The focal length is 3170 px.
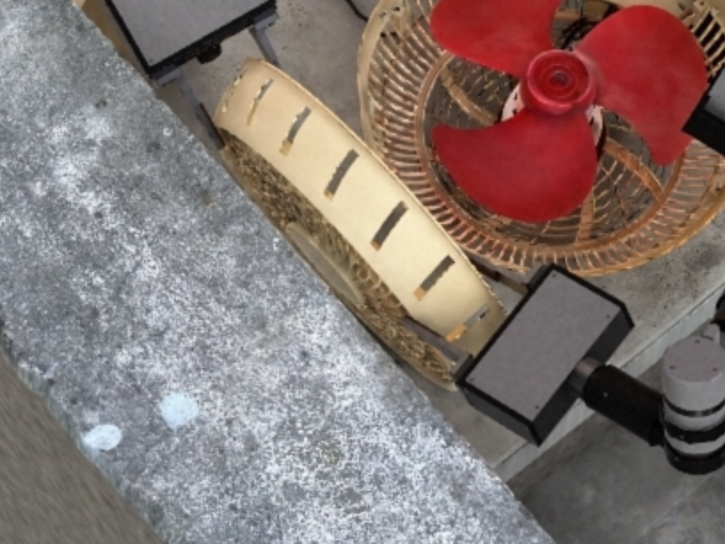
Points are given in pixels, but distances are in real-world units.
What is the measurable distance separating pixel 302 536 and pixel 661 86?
0.699 meters

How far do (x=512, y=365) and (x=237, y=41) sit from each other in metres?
0.664

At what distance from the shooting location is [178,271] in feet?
9.103

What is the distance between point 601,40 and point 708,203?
0.629 ft

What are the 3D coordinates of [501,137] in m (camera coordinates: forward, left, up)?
(3.099, -0.136, 0.131)

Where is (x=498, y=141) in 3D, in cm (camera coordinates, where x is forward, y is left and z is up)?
(309.8, -13.3, 12.7)

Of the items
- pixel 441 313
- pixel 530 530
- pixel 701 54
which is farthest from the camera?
pixel 701 54

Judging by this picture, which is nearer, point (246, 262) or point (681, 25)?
point (246, 262)

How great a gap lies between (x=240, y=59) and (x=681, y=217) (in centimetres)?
48.5

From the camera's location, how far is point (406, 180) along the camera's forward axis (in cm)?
324.4

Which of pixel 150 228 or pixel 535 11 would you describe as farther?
pixel 535 11

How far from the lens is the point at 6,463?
307.6cm

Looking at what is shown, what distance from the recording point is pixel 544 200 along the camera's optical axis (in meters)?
3.062

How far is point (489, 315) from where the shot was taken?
9.466 feet

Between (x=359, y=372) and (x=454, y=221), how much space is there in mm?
519

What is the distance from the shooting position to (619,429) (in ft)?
11.624

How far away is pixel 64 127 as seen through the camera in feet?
9.301

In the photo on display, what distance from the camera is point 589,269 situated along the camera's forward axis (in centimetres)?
310.6

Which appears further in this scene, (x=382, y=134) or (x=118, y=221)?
(x=382, y=134)

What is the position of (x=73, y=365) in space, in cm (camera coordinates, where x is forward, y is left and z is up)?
(273.8, 24.9, -8.1)

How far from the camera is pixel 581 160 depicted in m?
3.065

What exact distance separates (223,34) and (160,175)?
21.4 centimetres

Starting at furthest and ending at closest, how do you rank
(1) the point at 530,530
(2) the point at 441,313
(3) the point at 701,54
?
(3) the point at 701,54
(2) the point at 441,313
(1) the point at 530,530
